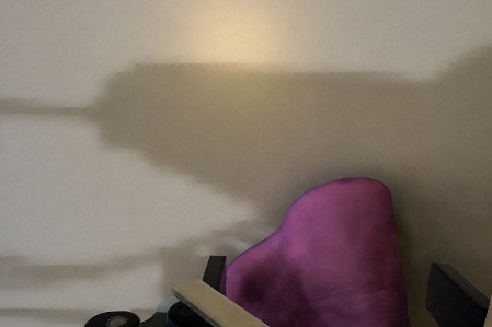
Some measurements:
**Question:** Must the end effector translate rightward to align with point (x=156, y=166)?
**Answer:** nope

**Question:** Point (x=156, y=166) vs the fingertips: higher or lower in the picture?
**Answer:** higher

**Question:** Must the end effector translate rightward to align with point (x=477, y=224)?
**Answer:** yep

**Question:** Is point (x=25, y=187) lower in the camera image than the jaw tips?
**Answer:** nope

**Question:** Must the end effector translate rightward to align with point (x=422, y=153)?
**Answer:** yep

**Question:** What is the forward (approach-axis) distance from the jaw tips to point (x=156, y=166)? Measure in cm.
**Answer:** about 0.5 centimetres

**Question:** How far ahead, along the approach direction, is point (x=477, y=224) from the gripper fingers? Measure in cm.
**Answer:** about 0.7 centimetres

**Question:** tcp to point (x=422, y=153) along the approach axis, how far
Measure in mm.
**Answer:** about 6 millimetres

